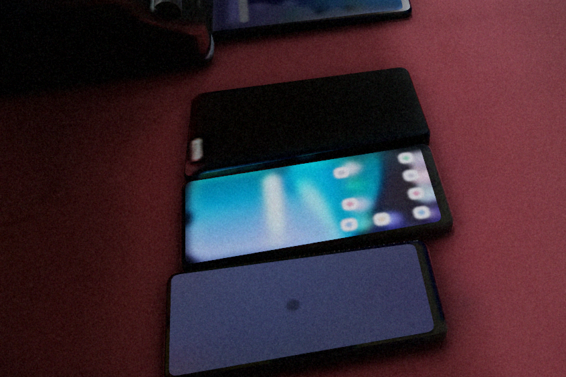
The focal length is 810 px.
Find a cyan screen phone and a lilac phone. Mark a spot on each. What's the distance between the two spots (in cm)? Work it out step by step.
Cyan screen phone: at (344, 187), depth ≈ 51.4 cm
Lilac phone: at (203, 329), depth ≈ 44.5 cm
Difference across the image ≈ 11.1 cm
Depth difference = 51.4 − 44.5 = 6.9 cm
Distance = √(difference across the image² + depth difference²) = √(11.1² + 6.9²) = 13.1 cm
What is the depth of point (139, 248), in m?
0.503
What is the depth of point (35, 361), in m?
0.452
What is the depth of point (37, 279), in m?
0.492
